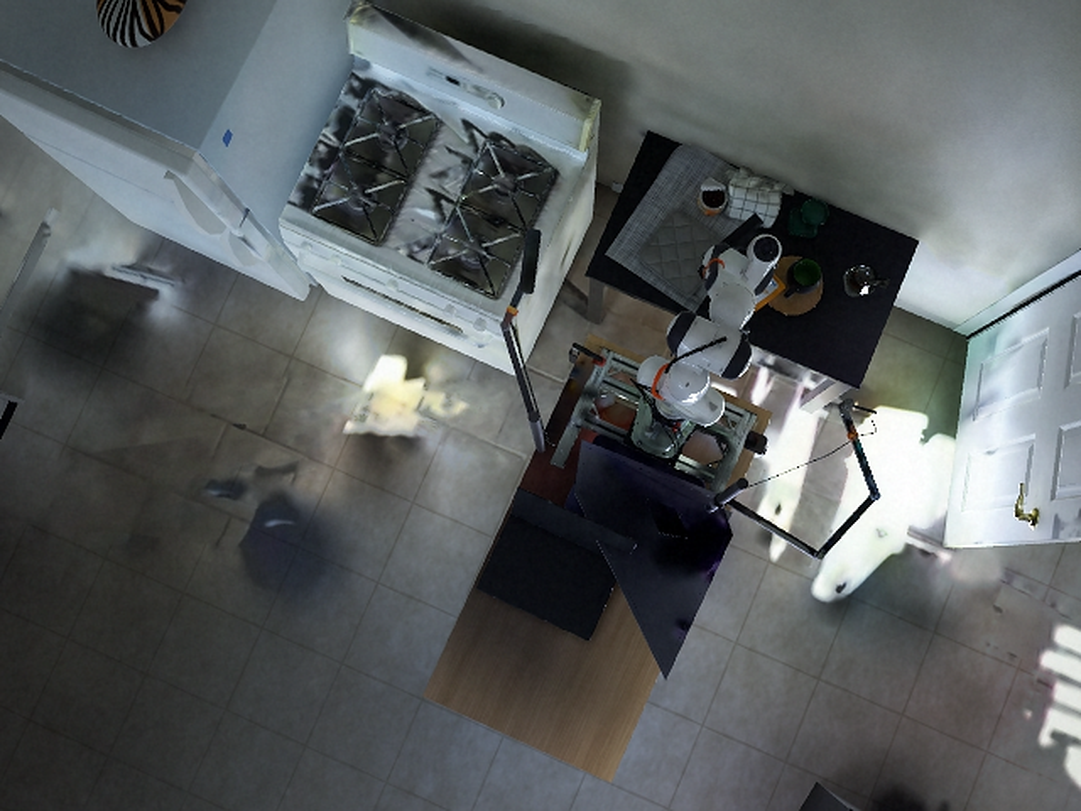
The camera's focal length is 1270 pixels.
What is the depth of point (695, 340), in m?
3.092
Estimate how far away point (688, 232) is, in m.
3.880
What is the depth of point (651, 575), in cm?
362.9
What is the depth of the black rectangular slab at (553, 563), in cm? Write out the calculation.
Actual span ≈ 36.5 cm
Edges: (499, 539), (611, 590)
Span in pixels = √((611 - 499)² + (590 - 539)²) = 123 px
Depth = focal length · actual span / span in pixels = 1270 · 36.5 / 123 = 376.9 cm
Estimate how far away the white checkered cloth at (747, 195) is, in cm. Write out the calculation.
Actual span ≈ 16.9 cm
Edges: (728, 187), (778, 209)
Span in pixels = √((778 - 728)² + (209 - 187)²) = 55 px
Depth = focal length · actual span / span in pixels = 1270 · 16.9 / 55 = 390.2 cm
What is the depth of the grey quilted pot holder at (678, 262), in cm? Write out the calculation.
Actual span ≈ 20.9 cm
Edges: (666, 282), (706, 228)
Span in pixels = √((706 - 666)² + (282 - 228)²) = 67 px
Depth = focal length · actual span / span in pixels = 1270 · 20.9 / 67 = 396.2 cm
